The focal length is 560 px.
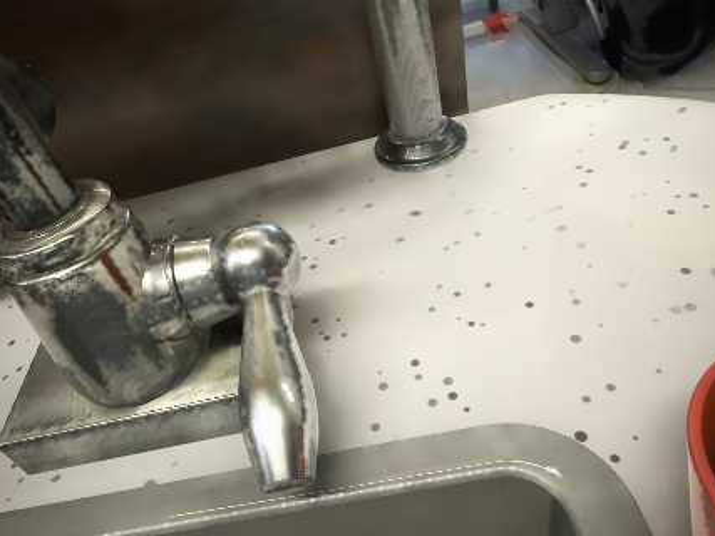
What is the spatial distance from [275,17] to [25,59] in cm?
11.5

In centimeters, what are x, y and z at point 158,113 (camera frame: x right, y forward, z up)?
(-9.8, 27.2, 7.6)

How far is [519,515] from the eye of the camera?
15.6 centimetres

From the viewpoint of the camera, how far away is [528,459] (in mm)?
147

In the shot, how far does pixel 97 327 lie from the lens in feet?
0.481

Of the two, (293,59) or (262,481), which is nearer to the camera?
(262,481)

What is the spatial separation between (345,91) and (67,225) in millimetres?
170

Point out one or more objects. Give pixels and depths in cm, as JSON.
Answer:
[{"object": "tap lever", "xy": [287, 464], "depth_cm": 13.2}]

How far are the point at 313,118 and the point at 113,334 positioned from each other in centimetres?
16.8

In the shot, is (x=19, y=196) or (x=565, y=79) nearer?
(x=19, y=196)

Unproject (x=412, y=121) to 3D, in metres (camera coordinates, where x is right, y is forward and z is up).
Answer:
(0.024, 0.252, 0.065)

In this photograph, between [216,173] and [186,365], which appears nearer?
[186,365]

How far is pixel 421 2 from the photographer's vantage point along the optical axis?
220mm

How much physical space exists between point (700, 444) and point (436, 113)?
185mm

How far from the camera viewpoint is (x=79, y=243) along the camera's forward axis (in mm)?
137

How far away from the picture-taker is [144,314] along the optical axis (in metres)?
0.152

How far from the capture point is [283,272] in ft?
0.517

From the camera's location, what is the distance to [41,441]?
0.168 m
